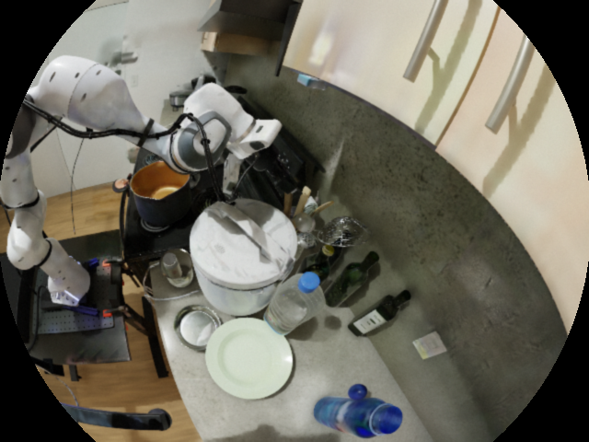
**Question:** From the camera's point of view, how much farther is the pot @ (156,191) than the dark green glass bottle @ (341,284)? Reply in plain English.
**Answer:** Just about 146 millimeters.

**Question:** From the camera's point of view, how much farther is the white plate @ (231,364) than the blue bottle @ (387,418)? Reply in plain English.
**Answer:** Just about 223 millimeters.

**Question:** Guess how far point (242,324) is from the lens. Reply in plain English.
**Answer:** The depth is 512 millimeters.

**Question:** How far does the clear plastic bottle @ (291,306) lie from the point of view of this shot? Reply in plain English.
**Answer:** The depth is 402 millimeters.

**Question:** How far does the white cylindrical container @ (226,258) sit from the blue bottle @ (387,418)? Reply in plain English.
**Answer:** Approximately 456 millimeters.

**Question:** What's the range from the camera to the white cylindrical container @ (226,258)? Reply in plain English.
**Answer:** Estimated at 405 millimeters.

**Question:** Depth to point (417,215), please. Reply in plain English.
**Answer:** About 415 millimeters from the camera.

**Question:** For this image, is the camera closer to point (271,50) or not, when compared with point (199,342)? Write 1 for yes and 0 for no.
**Answer:** 0

